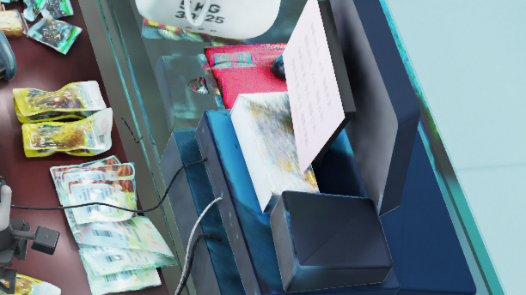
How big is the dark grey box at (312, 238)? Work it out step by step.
Physical span ≈ 19.5 cm
Edges: (274, 243), (383, 231)
Apparent span = √((383 − 274)² + (243 − 231)²) = 110 px
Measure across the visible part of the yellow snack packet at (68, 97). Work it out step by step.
Physical span ≈ 16.9 cm
Edges: (16, 102), (101, 94)
Apparent span = √((101 − 16)² + (102 − 94)²) = 85 px
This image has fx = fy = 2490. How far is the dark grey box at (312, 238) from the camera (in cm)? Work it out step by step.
Distance = focal length × physical span ÷ apparent span = 2490 × 19.5 ÷ 110 = 441.4 cm
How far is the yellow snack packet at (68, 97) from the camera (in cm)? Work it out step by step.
Distance = focal length × physical span ÷ apparent span = 2490 × 16.9 ÷ 85 = 495.1 cm
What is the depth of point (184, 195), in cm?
453.4
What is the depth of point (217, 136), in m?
4.48
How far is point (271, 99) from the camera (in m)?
4.48
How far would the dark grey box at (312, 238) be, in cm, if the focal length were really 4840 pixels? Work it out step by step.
Distance = focal length × physical span ÷ apparent span = 4840 × 19.5 ÷ 110 = 858.0 cm
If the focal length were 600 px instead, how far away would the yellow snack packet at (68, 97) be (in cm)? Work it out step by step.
Distance = focal length × physical span ÷ apparent span = 600 × 16.9 ÷ 85 = 119.3 cm
